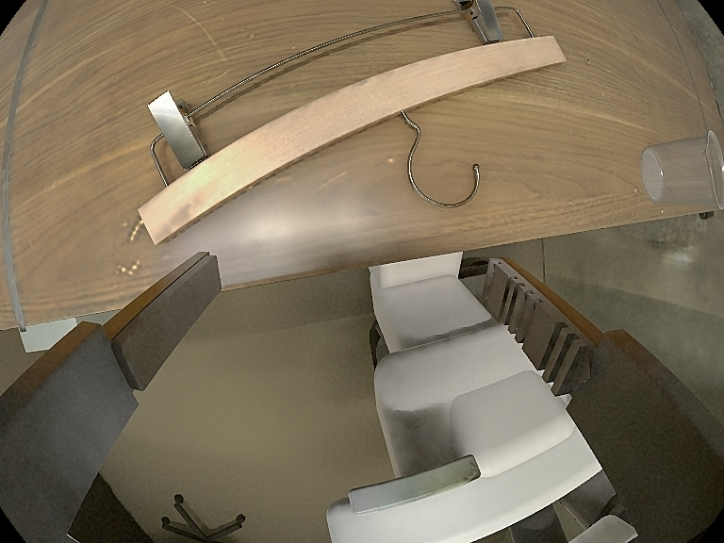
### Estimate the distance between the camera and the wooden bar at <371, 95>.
158 millimeters

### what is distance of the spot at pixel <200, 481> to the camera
1109 millimeters

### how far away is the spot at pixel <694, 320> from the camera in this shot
448 millimeters

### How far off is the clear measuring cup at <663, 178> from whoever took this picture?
181 millimeters

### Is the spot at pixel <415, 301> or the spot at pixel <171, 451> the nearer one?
the spot at pixel <415, 301>

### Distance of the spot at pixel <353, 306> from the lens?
1087 millimeters

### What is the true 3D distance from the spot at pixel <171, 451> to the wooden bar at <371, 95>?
1645 millimeters

